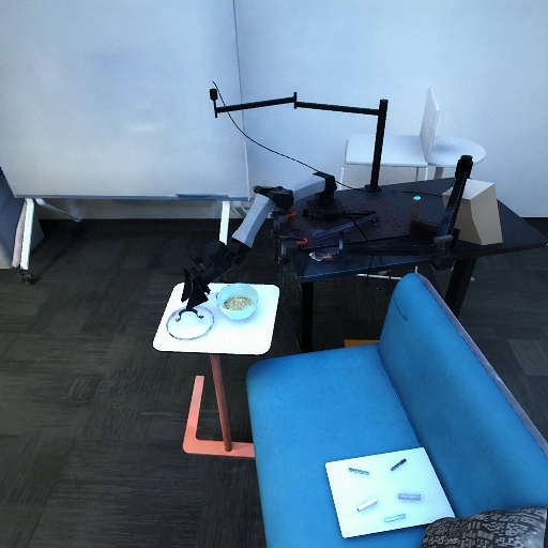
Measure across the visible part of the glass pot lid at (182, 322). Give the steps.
True size ≈ 16.6 cm
Endpoints: (166, 322), (213, 322)
Apparent size = 213 - 166 = 47 px
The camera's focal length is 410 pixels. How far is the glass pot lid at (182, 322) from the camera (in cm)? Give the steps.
Depth = focal length · true size / apparent size = 410 · 16.6 / 47 = 144.8 cm
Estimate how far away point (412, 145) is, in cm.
234.1
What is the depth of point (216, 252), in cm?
133.5
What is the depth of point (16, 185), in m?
2.632
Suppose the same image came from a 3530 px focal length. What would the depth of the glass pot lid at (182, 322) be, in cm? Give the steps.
Depth = focal length · true size / apparent size = 3530 · 16.6 / 47 = 1246.8 cm
